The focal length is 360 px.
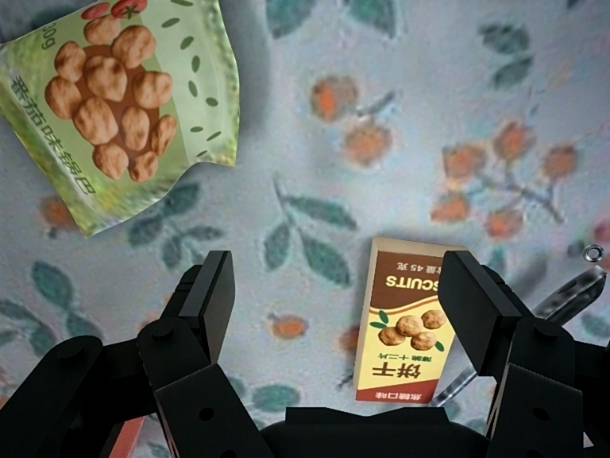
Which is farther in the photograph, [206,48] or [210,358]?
[206,48]

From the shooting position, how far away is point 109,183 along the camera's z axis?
163mm

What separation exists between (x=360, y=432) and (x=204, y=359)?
36 millimetres

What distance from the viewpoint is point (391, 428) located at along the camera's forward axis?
66mm

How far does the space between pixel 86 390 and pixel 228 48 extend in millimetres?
129

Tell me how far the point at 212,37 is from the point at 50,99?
0.237ft

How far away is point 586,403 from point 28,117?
0.728 feet

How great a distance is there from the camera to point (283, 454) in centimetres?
6.1

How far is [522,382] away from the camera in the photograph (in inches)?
2.64

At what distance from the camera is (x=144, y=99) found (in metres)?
0.144

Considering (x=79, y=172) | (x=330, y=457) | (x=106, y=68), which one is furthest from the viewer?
(x=79, y=172)

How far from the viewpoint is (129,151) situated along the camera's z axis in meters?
0.153

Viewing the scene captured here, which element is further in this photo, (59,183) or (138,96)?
(59,183)

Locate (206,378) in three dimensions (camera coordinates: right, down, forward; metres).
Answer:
(-0.019, 0.028, 0.068)

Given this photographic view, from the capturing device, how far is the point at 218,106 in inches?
6.07

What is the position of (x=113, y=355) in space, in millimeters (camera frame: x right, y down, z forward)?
(-46, 30, 86)

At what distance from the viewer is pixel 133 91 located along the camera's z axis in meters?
0.143
